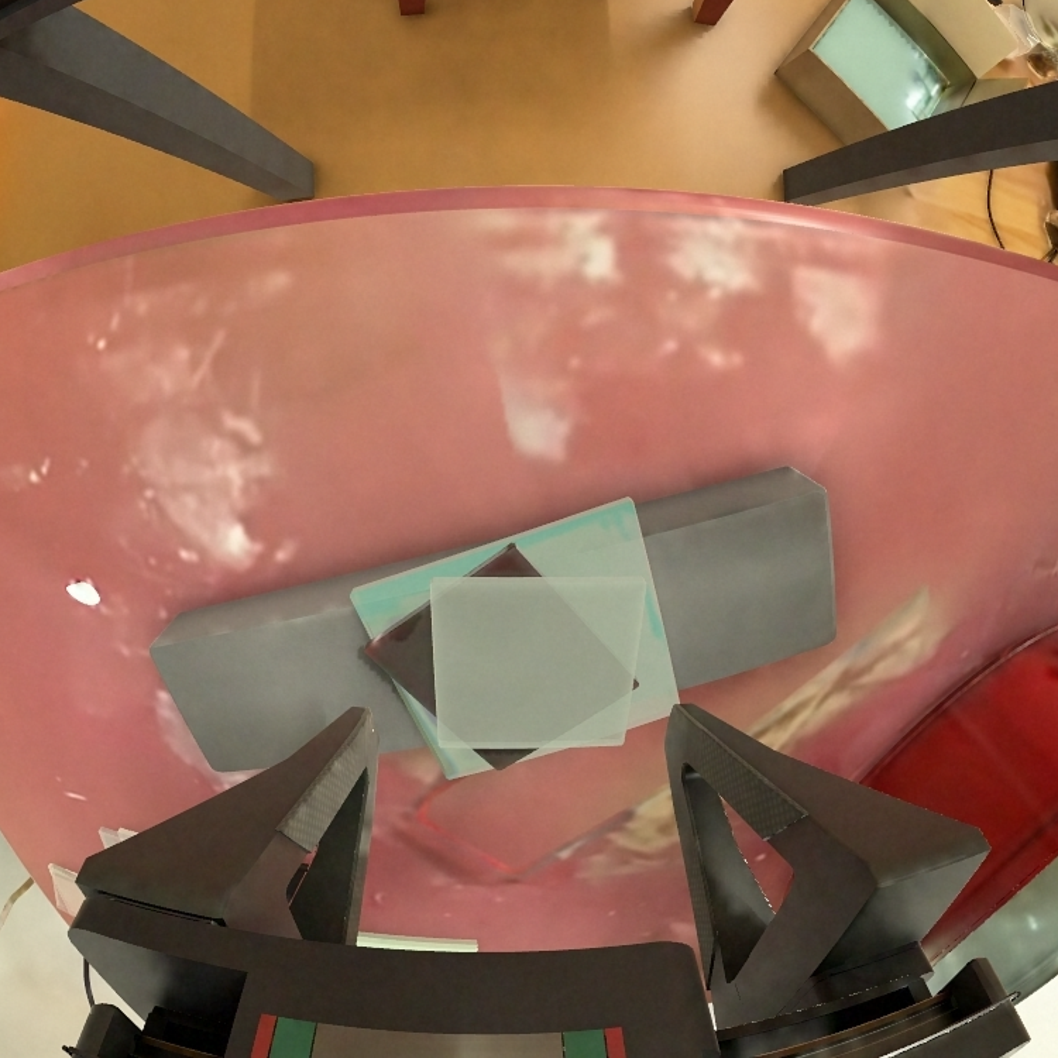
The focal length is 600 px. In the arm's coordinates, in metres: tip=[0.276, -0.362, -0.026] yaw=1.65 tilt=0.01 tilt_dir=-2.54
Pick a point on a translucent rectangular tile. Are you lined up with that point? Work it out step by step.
Translucent rectangular tile: at (533, 691)
Where the gripper would land: (520, 677)
Gap right in the picture ~ 0.004 m
Gap up in the picture ~ -0.004 m
Picture right, in the arm's axes = (cos(yaw), sin(yaw)) = (cos(1.65), sin(1.65)) = (-0.079, 0.997)
Picture up, in the arm's axes = (-sin(yaw), cos(yaw)) = (-0.997, -0.079)
Move = gap right * picture right + gap up * picture up = 0.004 * (-0.079, 0.997) + (-0.004) * (-0.997, -0.079) = (0.004, 0.004) m
Goal = tip + move = (0.276, -0.362) + (0.004, 0.004) = (0.280, -0.358) m
Distance to move = sqrt(0.004**2 + 0.004**2) = 0.006 m
Lined up (within 0.02 m)? 0.006 < 0.02, so yes
